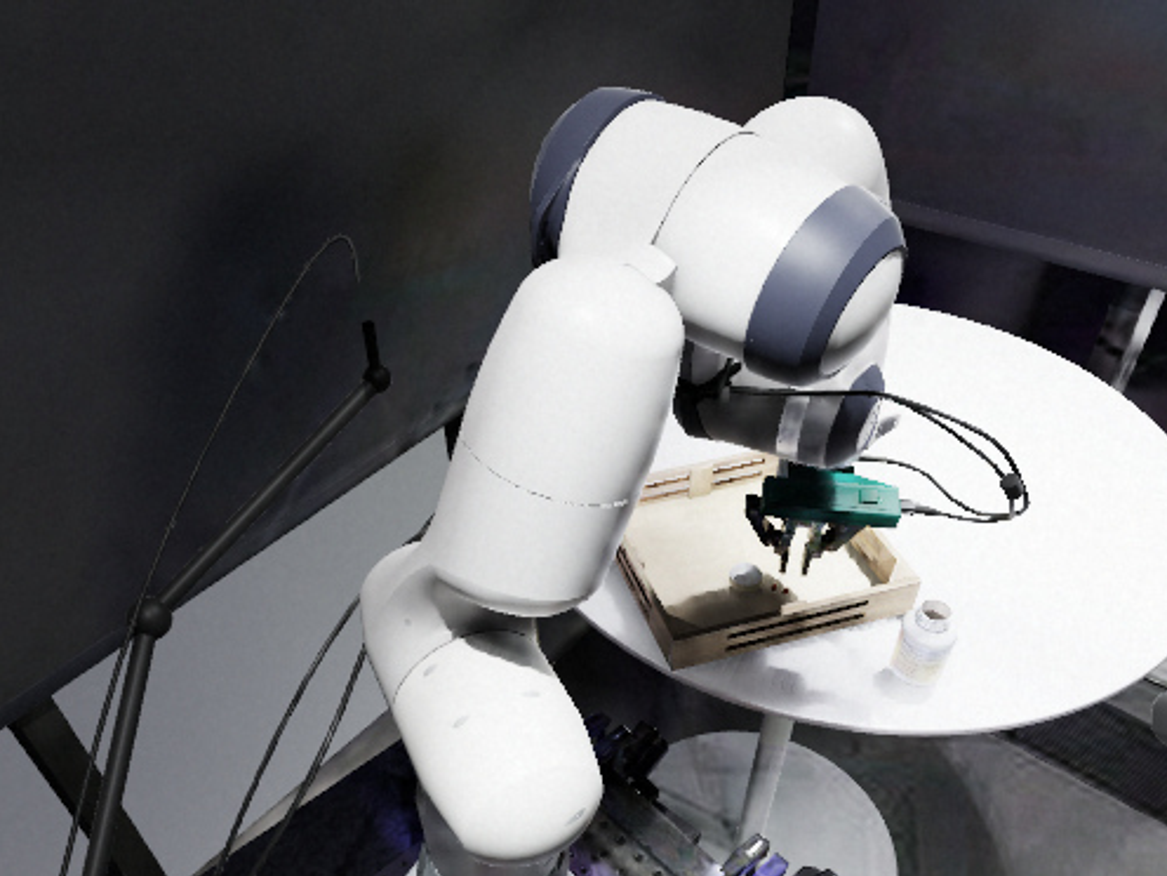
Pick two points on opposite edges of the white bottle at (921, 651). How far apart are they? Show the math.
Physical size ~ 9.8 cm
Opposite edges: (911, 684), (939, 600)
Apparent size = sqrt((939 - 911)**2 + (684 - 600)**2) = 89 px
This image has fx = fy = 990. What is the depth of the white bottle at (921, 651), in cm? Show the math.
Distance = focal length * physical size / apparent size = 990 * 9.8 / 89 = 109.0 cm
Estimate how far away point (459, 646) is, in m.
0.629
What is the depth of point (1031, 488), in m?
1.295
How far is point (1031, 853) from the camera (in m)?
2.036
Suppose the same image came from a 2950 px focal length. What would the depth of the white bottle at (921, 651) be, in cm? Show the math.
Distance = focal length * physical size / apparent size = 2950 * 9.8 / 89 = 324.8 cm
